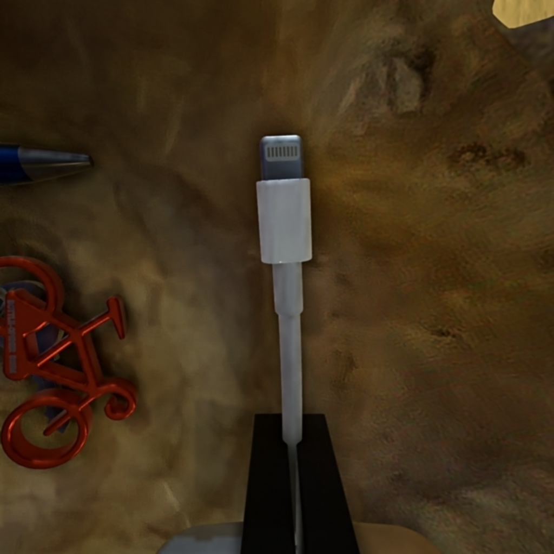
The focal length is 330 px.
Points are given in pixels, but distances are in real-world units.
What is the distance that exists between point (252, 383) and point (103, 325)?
0.152ft

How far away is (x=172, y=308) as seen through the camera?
3.65 inches

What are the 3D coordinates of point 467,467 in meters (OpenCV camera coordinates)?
(0.042, 0.042, 0.072)

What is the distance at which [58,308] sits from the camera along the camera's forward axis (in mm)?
85

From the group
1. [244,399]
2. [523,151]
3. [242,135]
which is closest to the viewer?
[523,151]

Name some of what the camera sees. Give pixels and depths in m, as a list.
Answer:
- white adapter (285, 200): 0.050 m
- blue pen (30, 164): 0.077 m

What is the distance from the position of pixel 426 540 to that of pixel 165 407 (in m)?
0.075

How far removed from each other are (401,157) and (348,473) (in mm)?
77

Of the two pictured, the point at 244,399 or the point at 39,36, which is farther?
the point at 244,399

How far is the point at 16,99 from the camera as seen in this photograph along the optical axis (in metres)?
0.077

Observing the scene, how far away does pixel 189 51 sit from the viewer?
0.068 metres

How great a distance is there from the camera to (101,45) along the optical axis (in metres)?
0.069

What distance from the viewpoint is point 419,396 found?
2.97 inches

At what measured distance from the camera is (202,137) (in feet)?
0.252

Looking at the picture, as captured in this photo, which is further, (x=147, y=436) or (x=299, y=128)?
(x=147, y=436)

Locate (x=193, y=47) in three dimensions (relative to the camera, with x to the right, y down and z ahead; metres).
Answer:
(-0.017, -0.047, 0.067)

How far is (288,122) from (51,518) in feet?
0.424

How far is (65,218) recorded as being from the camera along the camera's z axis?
0.089m
